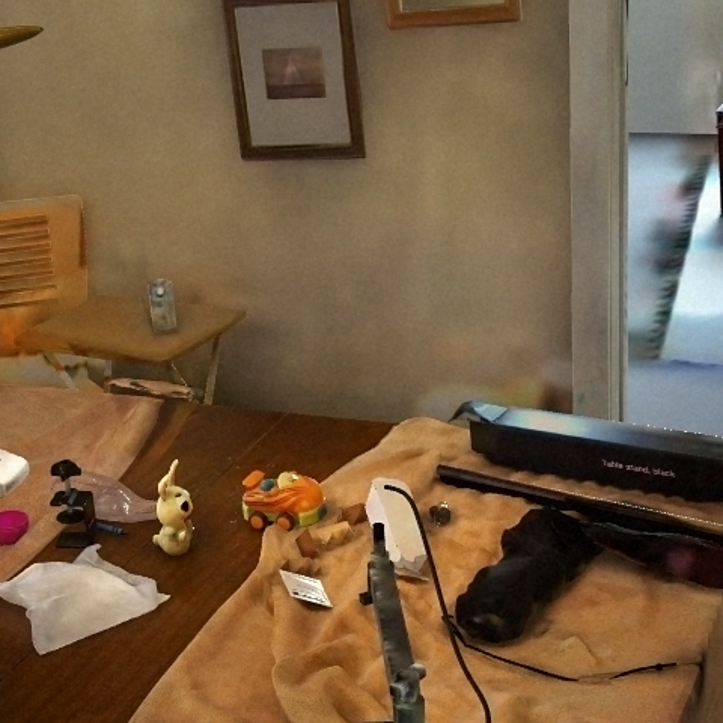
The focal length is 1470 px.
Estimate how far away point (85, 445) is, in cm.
249.1
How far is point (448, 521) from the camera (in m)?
2.08
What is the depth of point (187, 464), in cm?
239.0
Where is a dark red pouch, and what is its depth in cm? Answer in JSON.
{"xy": [671, 555], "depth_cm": 186.7}
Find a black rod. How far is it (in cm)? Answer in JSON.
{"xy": [451, 475], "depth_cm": 220.3}
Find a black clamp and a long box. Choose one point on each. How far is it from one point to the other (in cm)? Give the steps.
Black clamp: at (77, 538), depth ≈ 217.1 cm
Long box: at (592, 446), depth ≈ 214.6 cm
Difference in the image plane ≈ 76.4 cm
Depth difference = 217.1 - 214.6 = 2.5 cm
Total distance = √(difference in the image plane² + depth difference²) = √(76.4² + 2.5²) = 76.4 cm
